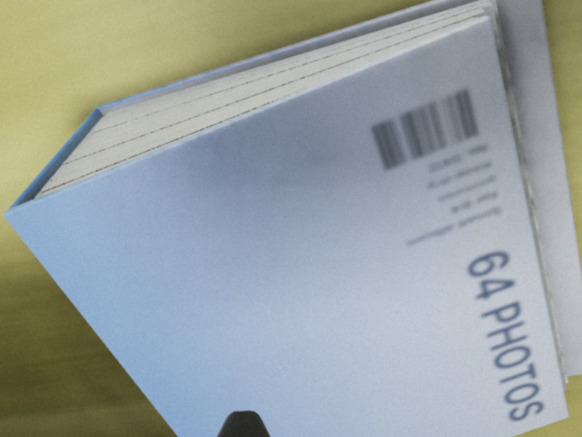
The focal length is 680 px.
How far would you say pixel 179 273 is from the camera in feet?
0.585

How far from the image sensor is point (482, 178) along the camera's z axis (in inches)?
6.87

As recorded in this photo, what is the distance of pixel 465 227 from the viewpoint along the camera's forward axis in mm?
183

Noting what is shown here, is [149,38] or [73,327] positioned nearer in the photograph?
[149,38]

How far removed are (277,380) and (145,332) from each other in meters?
0.044

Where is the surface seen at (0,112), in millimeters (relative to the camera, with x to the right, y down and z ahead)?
(-85, -31, 198)

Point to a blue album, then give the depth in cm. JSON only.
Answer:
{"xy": [401, 165], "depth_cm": 16.9}

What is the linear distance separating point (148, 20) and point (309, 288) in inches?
3.27

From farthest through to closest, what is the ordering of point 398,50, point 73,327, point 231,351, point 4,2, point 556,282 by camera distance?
point 73,327
point 556,282
point 231,351
point 4,2
point 398,50

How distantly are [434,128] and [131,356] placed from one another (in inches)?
4.10

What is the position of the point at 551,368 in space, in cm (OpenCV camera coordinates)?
(8.4, 4.9, 22.2)

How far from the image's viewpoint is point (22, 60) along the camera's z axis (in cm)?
18.6

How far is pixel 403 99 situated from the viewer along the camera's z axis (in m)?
0.158

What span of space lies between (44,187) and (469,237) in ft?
0.367

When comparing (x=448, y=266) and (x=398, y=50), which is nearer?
(x=398, y=50)

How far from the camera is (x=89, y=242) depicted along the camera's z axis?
16.9 cm

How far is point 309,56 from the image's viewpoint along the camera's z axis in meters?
0.172

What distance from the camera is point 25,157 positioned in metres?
0.207
